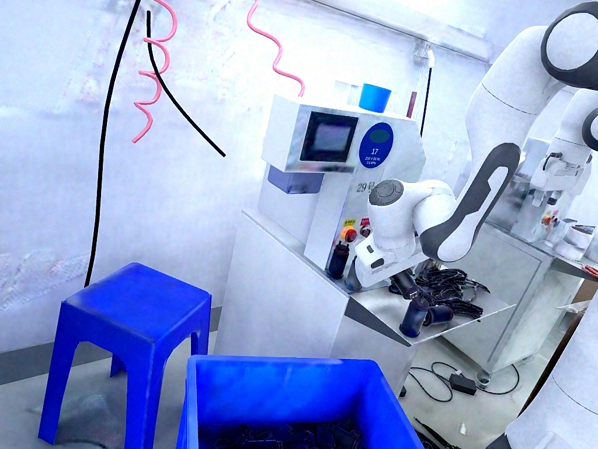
Operator: I need to know which is nearer the camera, the blue plastic stool located at [146, 322] or point [146, 157].
Robot: the blue plastic stool located at [146, 322]
Operator: Which one is more in the foreground, the black hank located at [452, 303] or the dark cylinder located at [414, 313]?
Robot: the dark cylinder
Operator: How far is point [229, 148] from where the picture was taken?
Robot: 157.4cm
Operator: Could you work out the distance between the blue plastic stool located at [146, 322] and the black hank located at [452, 303]?
Robot: 78.6cm
Operator: What's the range from the camera to point [72, 45]?
Robot: 114.0cm
Operator: What is the depth value of point [228, 116]?
Robot: 151.3cm
Operator: How far is point [368, 122] from where the picture was taken?
Robot: 101.0cm
